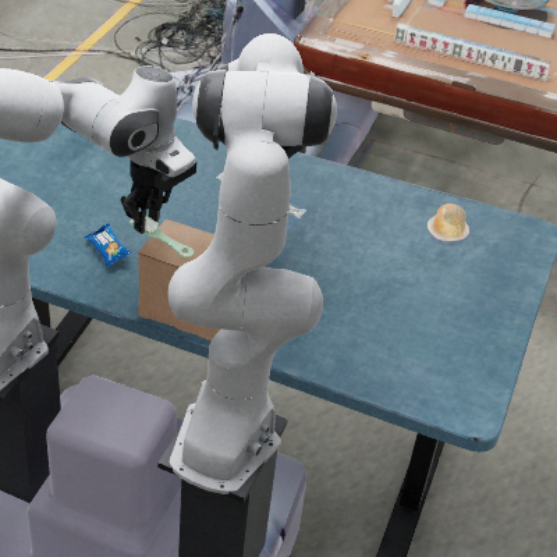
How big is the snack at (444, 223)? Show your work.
Actual span ≈ 8.7 cm
Edge pixels: (428, 228), (464, 219)
Apparent span = √((464 − 428)² + (228 − 219)²) = 37 px
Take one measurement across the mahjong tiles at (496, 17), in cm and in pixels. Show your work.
Actual span ≈ 26.2 cm
Edge pixels: (465, 10), (554, 31)
Apparent span = √((554 − 465)² + (31 − 10)²) = 91 px
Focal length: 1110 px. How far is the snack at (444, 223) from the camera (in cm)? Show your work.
Depth = focal length × actual span ÷ apparent span = 1110 × 8.7 ÷ 37 = 261.0 cm
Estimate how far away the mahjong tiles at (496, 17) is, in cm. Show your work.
Depth = focal length × actual span ÷ apparent span = 1110 × 26.2 ÷ 91 = 319.6 cm
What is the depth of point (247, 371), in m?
1.882
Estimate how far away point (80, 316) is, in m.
3.317
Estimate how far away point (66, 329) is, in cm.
327.6
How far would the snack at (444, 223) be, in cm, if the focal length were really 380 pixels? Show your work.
Depth = focal length × actual span ÷ apparent span = 380 × 8.7 ÷ 37 = 89.4 cm
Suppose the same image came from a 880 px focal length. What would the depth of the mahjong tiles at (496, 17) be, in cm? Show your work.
Depth = focal length × actual span ÷ apparent span = 880 × 26.2 ÷ 91 = 253.4 cm
